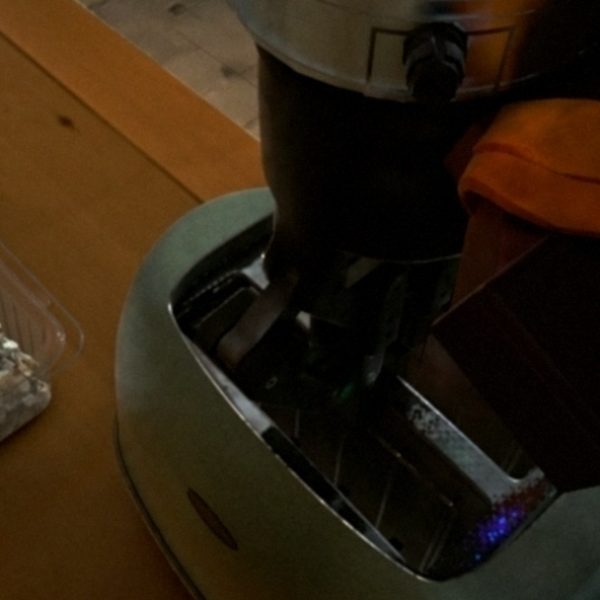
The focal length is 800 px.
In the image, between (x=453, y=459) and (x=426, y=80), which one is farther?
(x=453, y=459)

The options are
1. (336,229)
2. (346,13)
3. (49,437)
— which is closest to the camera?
(346,13)

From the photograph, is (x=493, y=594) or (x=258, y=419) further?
(x=258, y=419)

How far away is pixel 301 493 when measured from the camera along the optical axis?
27.3cm

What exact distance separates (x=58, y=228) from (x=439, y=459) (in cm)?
42.6

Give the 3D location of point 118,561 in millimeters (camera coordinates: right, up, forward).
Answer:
(-110, -158, 471)

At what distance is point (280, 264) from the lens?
22.8 centimetres

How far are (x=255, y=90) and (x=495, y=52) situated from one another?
2.064m

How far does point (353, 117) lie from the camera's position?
168mm

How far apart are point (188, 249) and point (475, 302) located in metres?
0.224

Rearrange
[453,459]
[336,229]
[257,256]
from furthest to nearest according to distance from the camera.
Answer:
[257,256] > [453,459] > [336,229]

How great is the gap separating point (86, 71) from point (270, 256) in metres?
0.583

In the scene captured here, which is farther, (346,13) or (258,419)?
(258,419)

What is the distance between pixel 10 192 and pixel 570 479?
60.2cm

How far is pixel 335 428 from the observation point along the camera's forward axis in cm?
36.0

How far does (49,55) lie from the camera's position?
2.481ft

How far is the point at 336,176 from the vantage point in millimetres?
186

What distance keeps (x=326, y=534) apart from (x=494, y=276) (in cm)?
16.8

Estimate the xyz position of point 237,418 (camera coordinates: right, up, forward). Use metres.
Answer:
(-0.023, -0.043, 0.288)

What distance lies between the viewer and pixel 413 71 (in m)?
0.142

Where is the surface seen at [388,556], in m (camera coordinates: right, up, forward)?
(0.029, -0.085, 0.261)

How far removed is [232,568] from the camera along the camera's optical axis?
318 millimetres

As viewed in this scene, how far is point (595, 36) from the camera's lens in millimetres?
157
